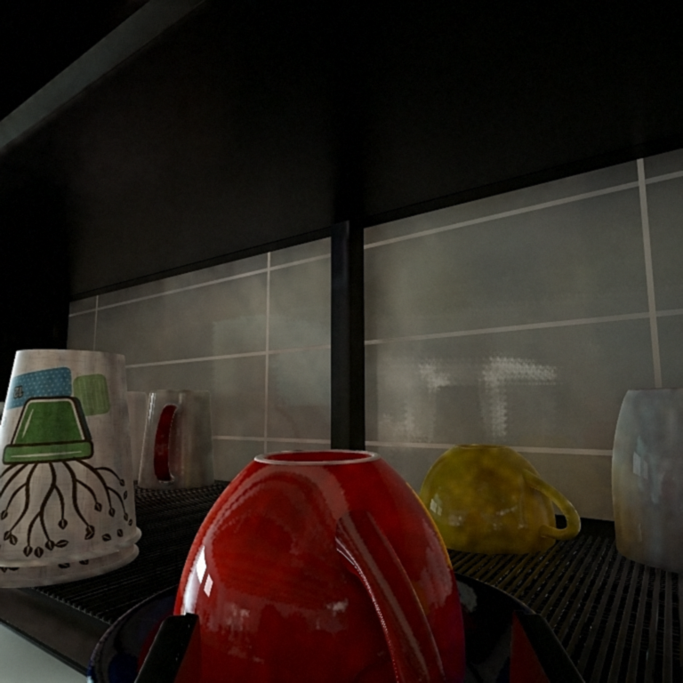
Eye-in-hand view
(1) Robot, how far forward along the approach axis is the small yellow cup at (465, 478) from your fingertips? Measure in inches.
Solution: 8.4 in
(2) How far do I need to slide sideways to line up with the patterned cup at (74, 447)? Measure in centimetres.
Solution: Left by 15.0 cm
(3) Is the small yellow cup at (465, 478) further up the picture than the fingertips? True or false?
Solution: True
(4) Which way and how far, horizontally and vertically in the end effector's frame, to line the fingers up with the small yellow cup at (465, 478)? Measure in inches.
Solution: Right by 3.1 in, down by 1.7 in
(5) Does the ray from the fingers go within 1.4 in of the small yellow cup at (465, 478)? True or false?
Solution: False
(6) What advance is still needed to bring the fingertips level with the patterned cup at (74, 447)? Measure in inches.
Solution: 6.4 in
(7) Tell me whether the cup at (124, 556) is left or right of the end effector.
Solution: Left
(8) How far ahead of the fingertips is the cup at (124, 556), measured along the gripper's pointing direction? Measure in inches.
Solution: 6.8 in
